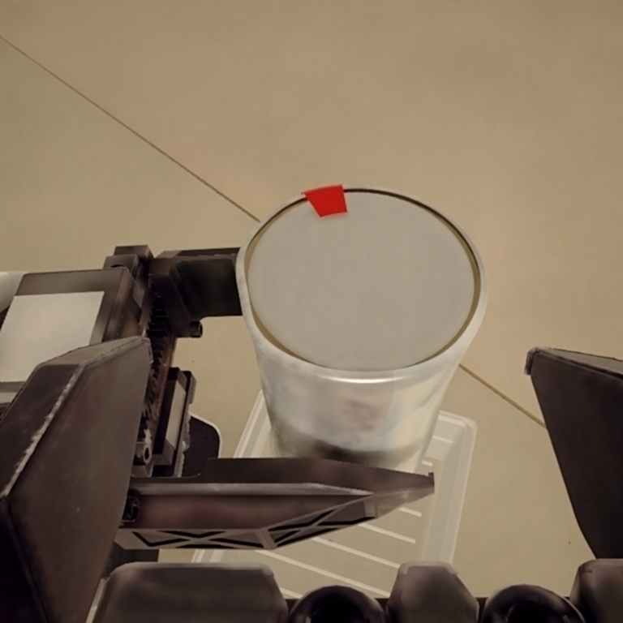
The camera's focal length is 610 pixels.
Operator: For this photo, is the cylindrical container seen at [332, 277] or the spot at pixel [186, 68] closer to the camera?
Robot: The cylindrical container seen at [332, 277]
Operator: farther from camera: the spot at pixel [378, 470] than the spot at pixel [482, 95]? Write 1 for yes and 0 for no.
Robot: 0
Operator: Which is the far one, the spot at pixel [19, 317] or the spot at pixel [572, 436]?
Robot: The spot at pixel [19, 317]
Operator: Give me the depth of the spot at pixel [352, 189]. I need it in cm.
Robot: Roughly 14.1cm
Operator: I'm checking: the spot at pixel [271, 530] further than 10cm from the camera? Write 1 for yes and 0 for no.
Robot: 1
